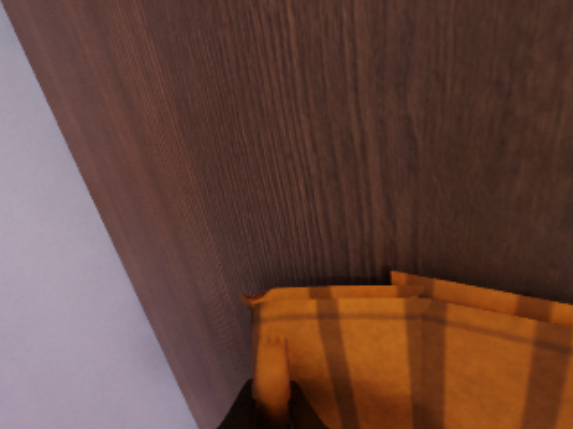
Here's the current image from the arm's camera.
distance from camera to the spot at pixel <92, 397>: 24 centimeters
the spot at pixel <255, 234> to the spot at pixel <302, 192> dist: 4 centimeters
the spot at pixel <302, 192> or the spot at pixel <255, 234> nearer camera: the spot at pixel <302, 192>
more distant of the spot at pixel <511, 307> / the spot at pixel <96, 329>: the spot at pixel <96, 329>
